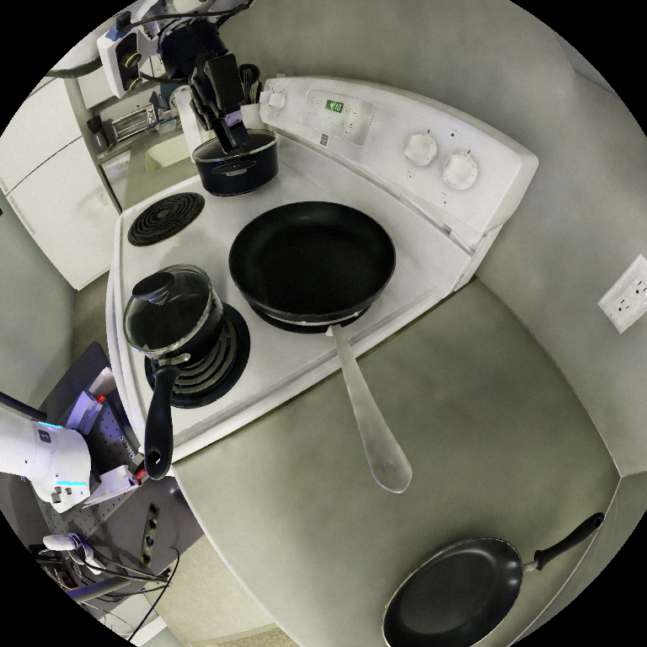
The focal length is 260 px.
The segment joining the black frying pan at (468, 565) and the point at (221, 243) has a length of 70.1 cm.
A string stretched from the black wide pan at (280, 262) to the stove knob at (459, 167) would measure 32.1 cm.
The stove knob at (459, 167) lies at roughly 25.5 cm from the camera.
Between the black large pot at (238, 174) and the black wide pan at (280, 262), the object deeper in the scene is the black large pot.
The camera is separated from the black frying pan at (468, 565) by 19.1 cm.
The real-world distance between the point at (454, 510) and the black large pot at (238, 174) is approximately 75.3 cm.
